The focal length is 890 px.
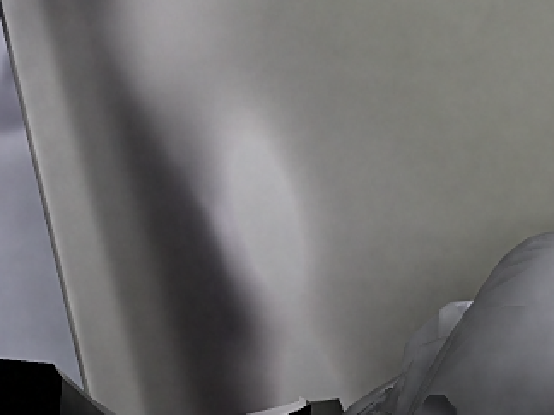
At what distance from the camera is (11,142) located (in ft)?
0.772

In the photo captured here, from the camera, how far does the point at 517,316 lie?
6.0cm

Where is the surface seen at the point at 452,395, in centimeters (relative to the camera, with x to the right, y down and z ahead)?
(1.2, 1.3, 5.9)

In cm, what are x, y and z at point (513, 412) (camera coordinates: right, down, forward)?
(1.6, 1.4, 5.7)

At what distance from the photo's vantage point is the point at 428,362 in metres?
0.072

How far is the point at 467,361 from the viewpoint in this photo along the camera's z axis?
0.196 ft

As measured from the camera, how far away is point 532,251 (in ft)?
0.218

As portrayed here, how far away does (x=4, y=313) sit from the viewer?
23.3 cm

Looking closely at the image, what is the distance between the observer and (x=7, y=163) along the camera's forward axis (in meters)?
0.235

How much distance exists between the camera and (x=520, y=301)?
6.1cm

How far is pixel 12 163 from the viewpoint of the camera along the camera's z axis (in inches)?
9.27
